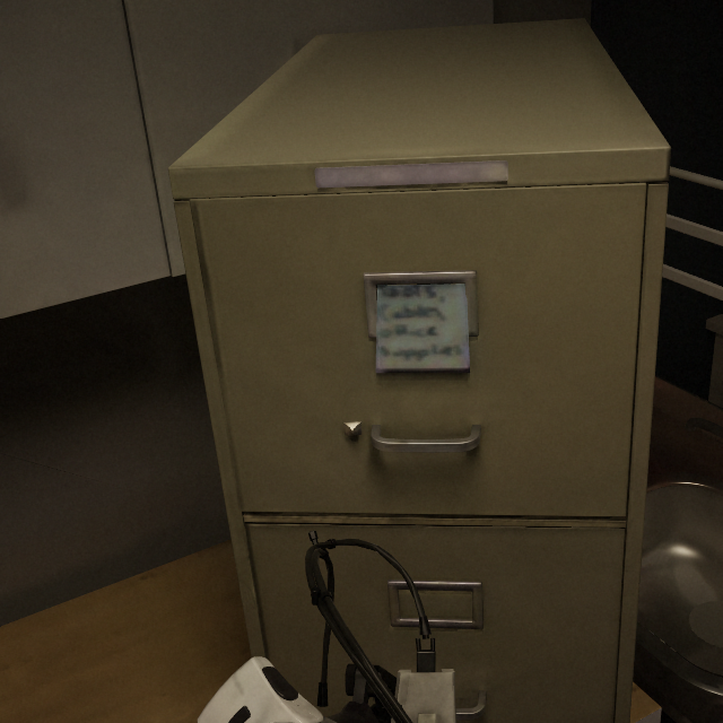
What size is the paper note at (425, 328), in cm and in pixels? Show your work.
True size ≈ 7.4 cm
Edges: (376, 328), (467, 328)
Size in the image = 467 − 376 = 91 px
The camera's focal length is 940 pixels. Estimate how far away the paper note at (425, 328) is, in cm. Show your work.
Distance = focal length × true size / size in the image = 940 × 7.4 / 91 = 76.4 cm
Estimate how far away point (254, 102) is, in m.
0.944
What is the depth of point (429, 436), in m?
0.815
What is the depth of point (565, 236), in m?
0.718
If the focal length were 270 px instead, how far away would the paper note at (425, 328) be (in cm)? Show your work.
Distance = focal length × true size / size in the image = 270 × 7.4 / 91 = 22.0 cm
